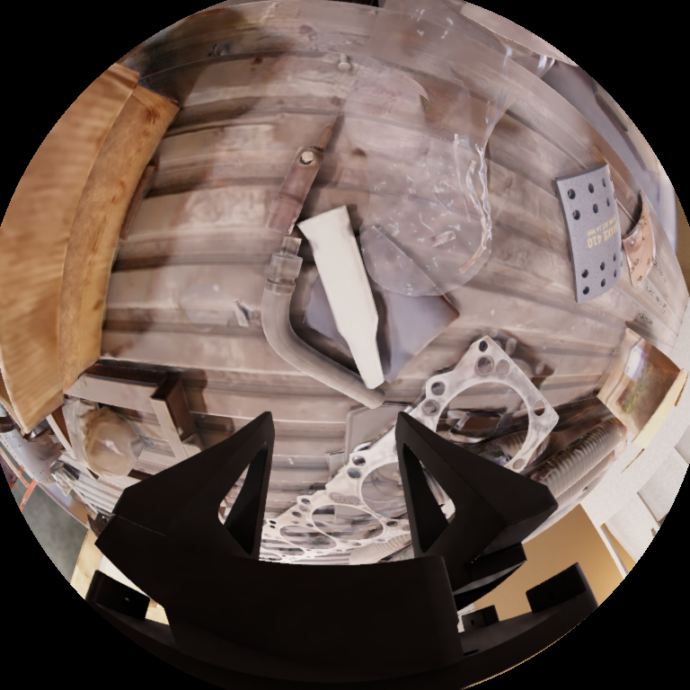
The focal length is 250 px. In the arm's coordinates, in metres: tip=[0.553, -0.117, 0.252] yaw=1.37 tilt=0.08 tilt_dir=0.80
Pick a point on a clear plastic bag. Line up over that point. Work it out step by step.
Clear plastic bag: at (461, 91)
Where the gripper would land: (323, 306)
Offset right in the picture ≈ 0.073 m
Offset up in the picture ≈ 0.182 m
Picture right, in the arm's axes = (cos(yaw), sin(yaw)) = (cos(1.37), sin(1.37)) = (0.199, 0.980)
Picture up, in the arm's axes = (-sin(yaw), cos(yaw)) = (-0.980, 0.199)
Move = offset right · picture right + offset up · picture up = 0.073 · (0.199, 0.980) + 0.182 · (-0.980, 0.199) = (-0.164, 0.108) m
Goal = tip + move = (0.553, -0.117) + (-0.164, 0.108) = (0.389, -0.009) m
Distance to move = √((-0.164)² + 0.108²) = 0.196 m
Lined up before moving (within 0.02 m)? 0.196 ≥ 0.02, so no
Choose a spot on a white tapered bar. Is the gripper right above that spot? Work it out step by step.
White tapered bar: at (343, 266)
Where the gripper would land: (323, 306)
Offset right in the picture ≈ 0.017 m
Offset up in the picture ≈ 0.045 m
Picture right, in the arm's axes = (cos(yaw), sin(yaw)) = (cos(1.37), sin(1.37)) = (0.199, 0.980)
Picture up, in the arm's axes = (-sin(yaw), cos(yaw)) = (-0.980, 0.199)
Move = offset right · picture right + offset up · picture up = 0.017 · (0.199, 0.980) + 0.045 · (-0.980, 0.199) = (-0.041, 0.026) m
Goal = tip + move = (0.553, -0.117) + (-0.041, 0.026) = (0.512, -0.091) m
Distance to move = √((-0.041)² + 0.026²) = 0.049 m
Lined up (within 0.02 m)? 0.049 ≥ 0.02, so no
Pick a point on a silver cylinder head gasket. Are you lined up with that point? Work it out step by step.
Silver cylinder head gasket: at (513, 378)
Where the gripper would land: (323, 306)
Offset right in the picture ≈ 0.253 m
Offset up in the picture ≈ -0.082 m
Picture right, in the arm's axes = (cos(yaw), sin(yaw)) = (cos(1.37), sin(1.37)) = (0.199, 0.980)
Picture up, in the arm's axes = (-sin(yaw), cos(yaw)) = (-0.980, 0.199)
Move = offset right · picture right + offset up · picture up = 0.253 · (0.199, 0.980) + (-0.082) · (-0.980, 0.199) = (0.131, 0.232) m
Goal = tip + move = (0.553, -0.117) + (0.131, 0.232) = (0.684, 0.115) m
Distance to move = √(0.131² + 0.232²) = 0.266 m
Lined up (within 0.02 m)? 0.266 ≥ 0.02, so no
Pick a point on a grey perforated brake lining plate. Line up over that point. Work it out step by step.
Grey perforated brake lining plate: at (602, 223)
Where the gripper would land: (323, 306)
Offset right in the picture ≈ 0.387 m
Offset up in the picture ≈ 0.164 m
Picture right, in the arm's axes = (cos(yaw), sin(yaw)) = (cos(1.37), sin(1.37)) = (0.199, 0.980)
Picture up, in the arm's axes = (-sin(yaw), cos(yaw)) = (-0.980, 0.199)
Move = offset right · picture right + offset up · picture up = 0.387 · (0.199, 0.980) + 0.164 · (-0.980, 0.199) = (-0.084, 0.412) m
Goal = tip + move = (0.553, -0.117) + (-0.084, 0.412) = (0.469, 0.295) m
Distance to move = √((-0.084)² + 0.412²) = 0.420 m
Lined up before moving (within 0.02 m)? 0.420 ≥ 0.02, so no
